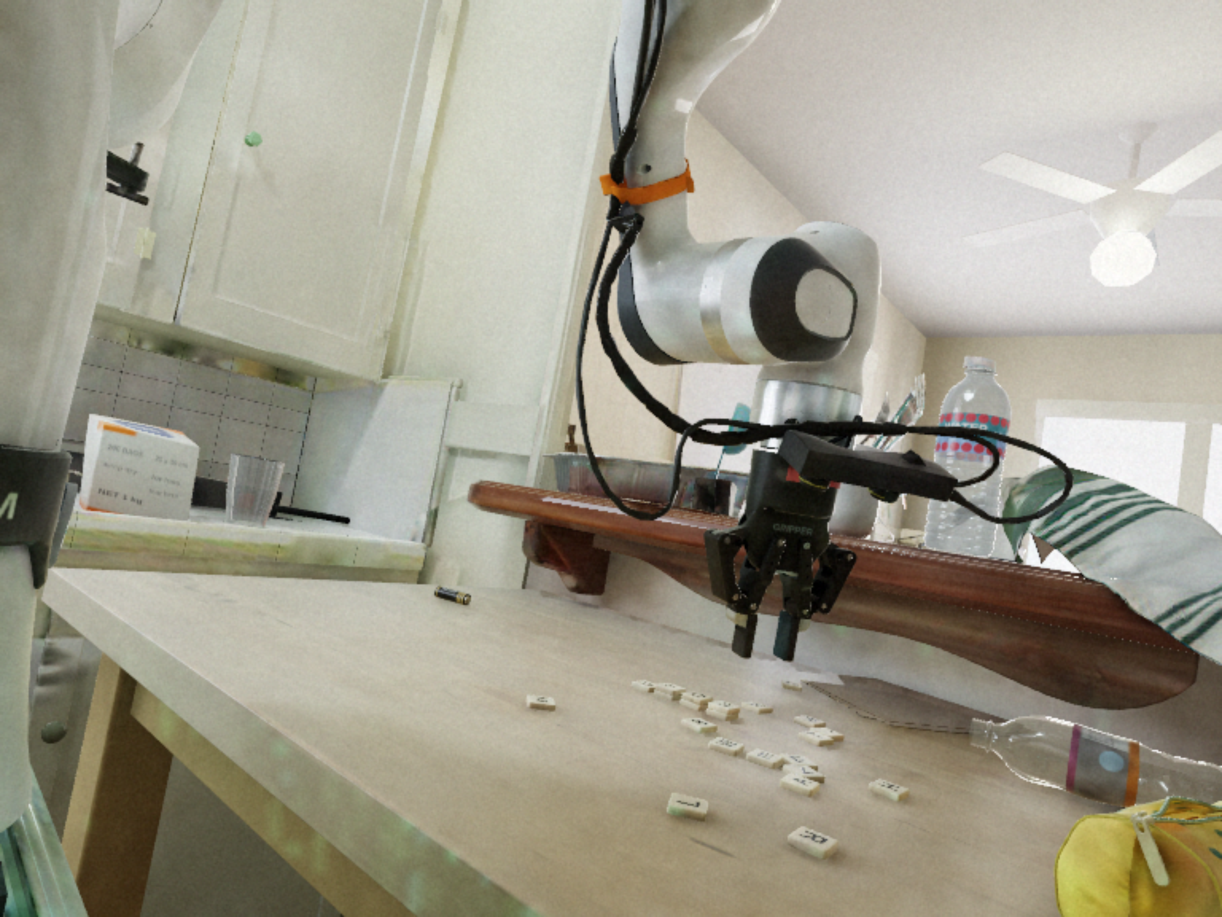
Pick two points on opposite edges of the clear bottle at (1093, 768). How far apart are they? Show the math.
Physical span: about 4.7 cm
Edge pixels: (1085, 799), (1104, 732)
Span in pixels = sqrt((1104 - 1085)^2 + (799 - 732)^2) = 70 px
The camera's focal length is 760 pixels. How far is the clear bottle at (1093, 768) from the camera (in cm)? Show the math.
Distance = focal length * physical span / span in pixels = 760 * 4.7 / 70 = 51.0 cm
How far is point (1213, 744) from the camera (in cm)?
68.6
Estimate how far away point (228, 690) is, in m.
0.445
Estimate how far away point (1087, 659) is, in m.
0.649
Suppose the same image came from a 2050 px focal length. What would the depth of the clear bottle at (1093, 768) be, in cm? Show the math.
Distance = focal length * physical span / span in pixels = 2050 * 4.7 / 70 = 137.6 cm
